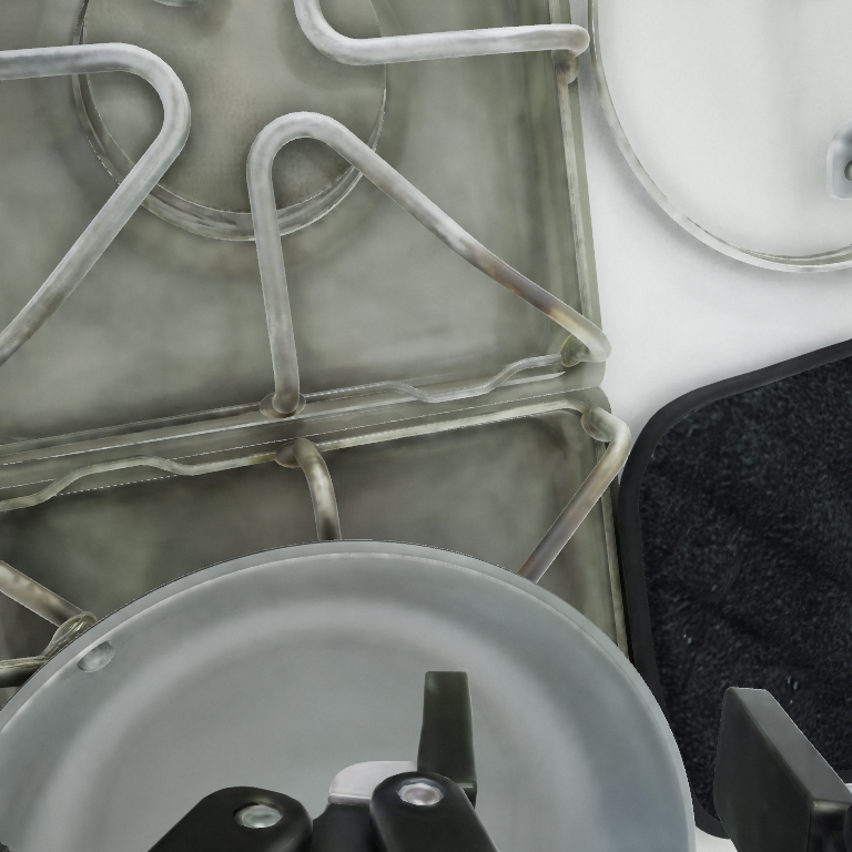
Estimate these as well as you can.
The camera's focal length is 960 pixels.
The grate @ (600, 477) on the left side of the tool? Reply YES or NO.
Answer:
NO
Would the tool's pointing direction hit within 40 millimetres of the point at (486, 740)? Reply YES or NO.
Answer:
NO
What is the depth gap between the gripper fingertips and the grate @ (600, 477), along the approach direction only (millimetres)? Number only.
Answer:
144
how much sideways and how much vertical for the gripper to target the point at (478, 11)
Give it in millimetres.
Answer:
left by 9; up by 167
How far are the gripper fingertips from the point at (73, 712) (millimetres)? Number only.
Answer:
156
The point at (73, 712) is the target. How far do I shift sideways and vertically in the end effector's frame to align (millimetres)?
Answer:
left by 121; down by 39
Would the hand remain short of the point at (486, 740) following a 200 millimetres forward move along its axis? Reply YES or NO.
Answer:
NO
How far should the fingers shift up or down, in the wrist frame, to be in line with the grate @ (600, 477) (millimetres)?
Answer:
up by 14
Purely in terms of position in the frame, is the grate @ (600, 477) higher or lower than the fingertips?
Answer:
higher
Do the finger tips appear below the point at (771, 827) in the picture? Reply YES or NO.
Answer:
NO
